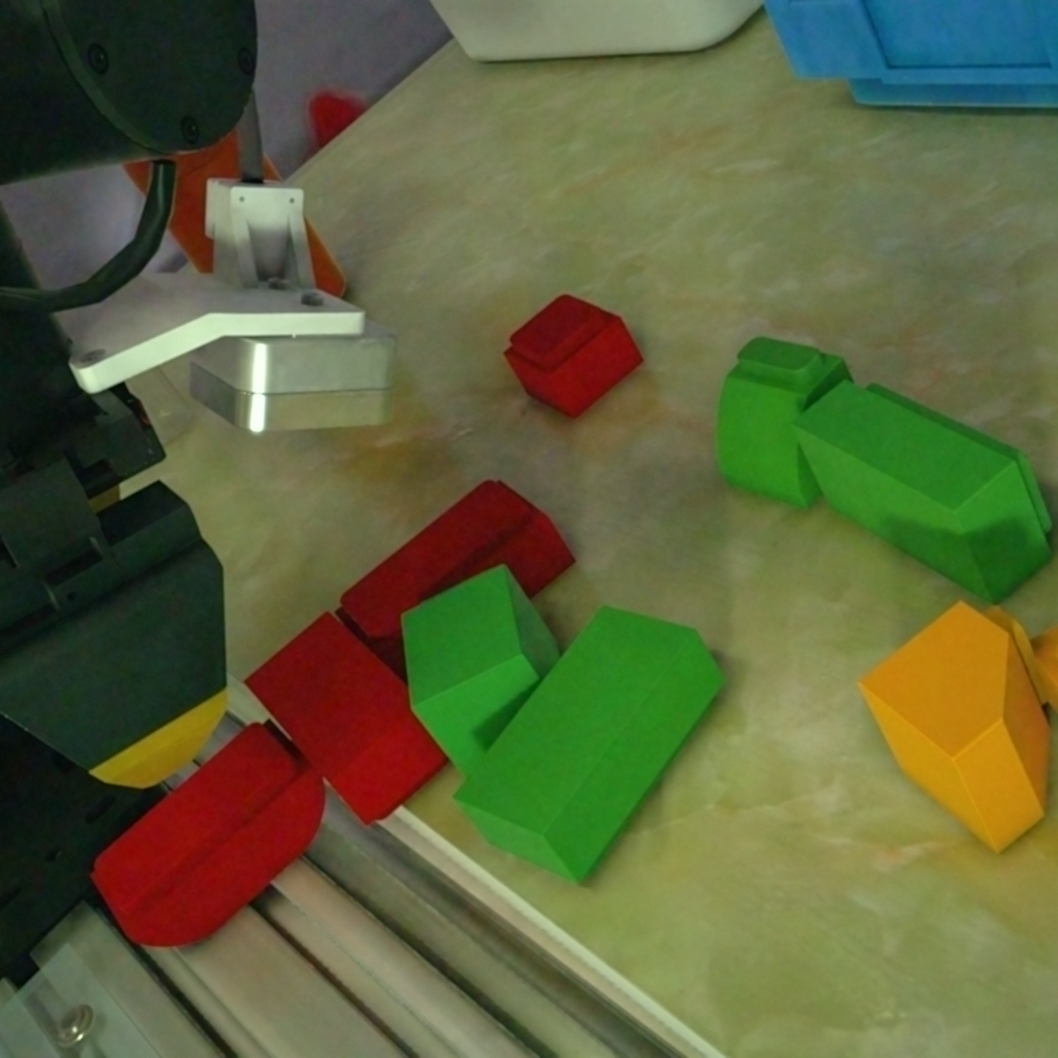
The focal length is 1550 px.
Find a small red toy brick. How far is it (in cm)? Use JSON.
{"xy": [566, 356], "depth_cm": 50.3}
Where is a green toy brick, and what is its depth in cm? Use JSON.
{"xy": [621, 732], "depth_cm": 36.0}
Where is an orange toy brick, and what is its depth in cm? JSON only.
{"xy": [947, 737], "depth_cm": 30.4}
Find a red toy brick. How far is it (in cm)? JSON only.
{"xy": [371, 752], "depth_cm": 39.9}
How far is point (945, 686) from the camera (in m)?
0.313
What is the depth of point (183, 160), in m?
0.605
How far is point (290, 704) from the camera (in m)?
0.427
